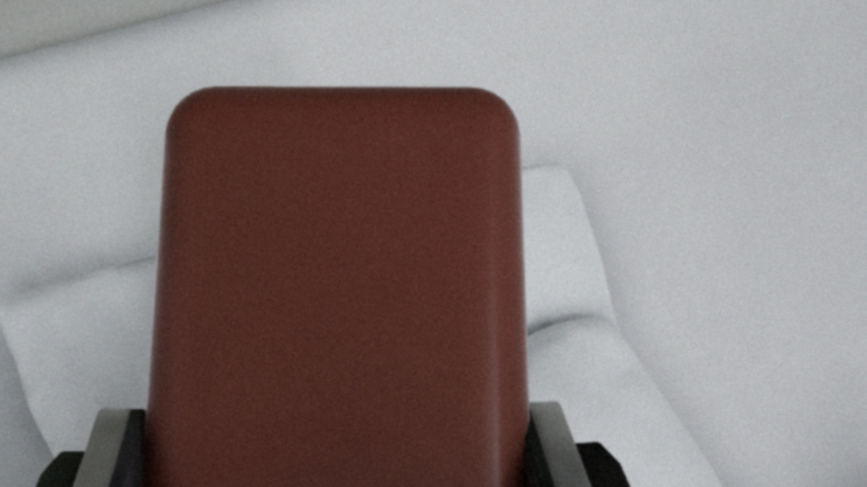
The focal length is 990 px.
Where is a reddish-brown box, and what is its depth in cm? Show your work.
Position in the image: (404, 428)
Edge pixels: (143, 439), (524, 439)
Size in pixels = 524 - 143 = 381 px
Actual size ≈ 5.2 cm
Depth = focal length * actual size / size in pixels = 990 * 5.2 / 381 = 13.5 cm
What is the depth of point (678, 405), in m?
0.281
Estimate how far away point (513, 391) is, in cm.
13.6
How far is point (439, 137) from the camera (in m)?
0.145
